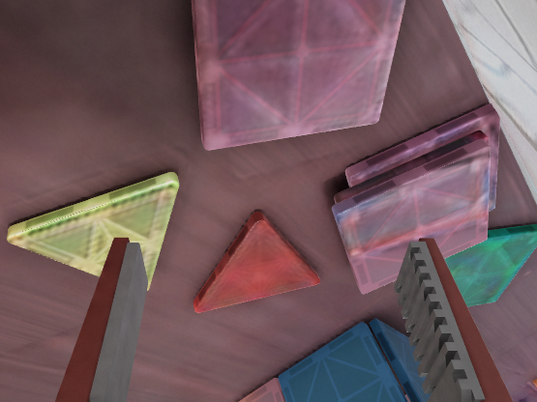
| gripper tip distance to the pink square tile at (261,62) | 73 millimetres |
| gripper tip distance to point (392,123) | 109 millimetres |
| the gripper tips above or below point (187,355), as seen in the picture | above |
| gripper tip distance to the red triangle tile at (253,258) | 106 millimetres |
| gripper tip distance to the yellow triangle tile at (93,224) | 94 millimetres |
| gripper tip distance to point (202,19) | 79 millimetres |
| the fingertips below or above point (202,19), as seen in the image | below |
